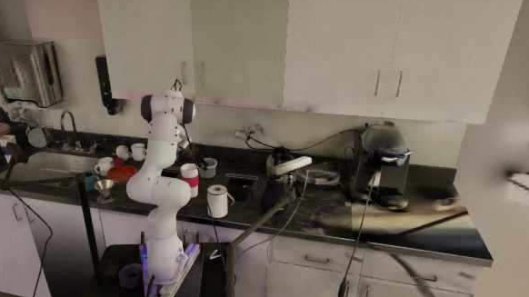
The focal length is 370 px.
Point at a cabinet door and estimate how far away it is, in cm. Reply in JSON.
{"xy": [231, 62], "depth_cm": 167.2}
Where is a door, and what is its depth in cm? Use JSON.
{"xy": [8, 223], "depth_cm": 214.0}
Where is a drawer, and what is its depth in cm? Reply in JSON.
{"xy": [421, 269], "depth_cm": 155.6}
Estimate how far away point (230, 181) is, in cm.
209.6
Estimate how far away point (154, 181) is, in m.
1.380
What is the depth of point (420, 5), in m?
1.394
